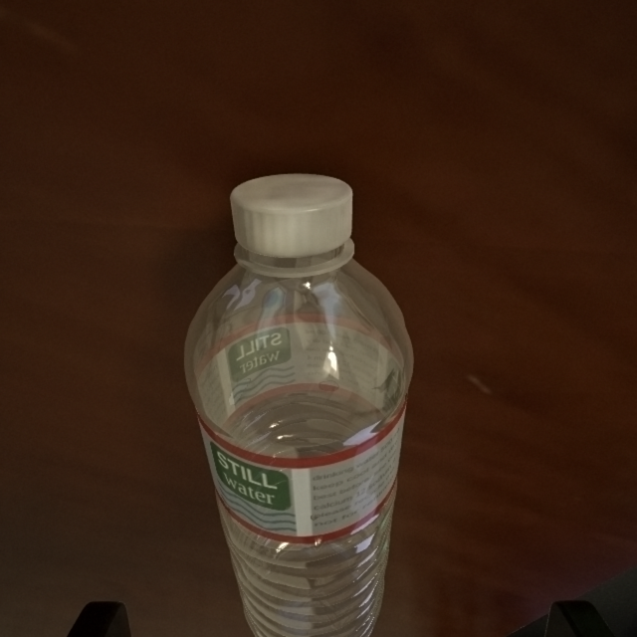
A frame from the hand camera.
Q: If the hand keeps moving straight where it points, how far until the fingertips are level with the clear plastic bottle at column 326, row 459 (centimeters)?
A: ~0.8 cm.
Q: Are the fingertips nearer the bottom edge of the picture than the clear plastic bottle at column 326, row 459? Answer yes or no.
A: Yes.
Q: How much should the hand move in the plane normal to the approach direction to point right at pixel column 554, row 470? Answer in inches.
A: Right 4.4 in; down 1.4 in.
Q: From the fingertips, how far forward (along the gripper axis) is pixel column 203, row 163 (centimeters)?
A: ~4.9 cm.
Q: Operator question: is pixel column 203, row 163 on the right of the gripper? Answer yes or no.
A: No.
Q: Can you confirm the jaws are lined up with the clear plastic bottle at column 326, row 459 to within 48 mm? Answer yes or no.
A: Yes.
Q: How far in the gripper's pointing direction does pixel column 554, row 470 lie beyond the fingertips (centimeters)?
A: ~10.0 cm.
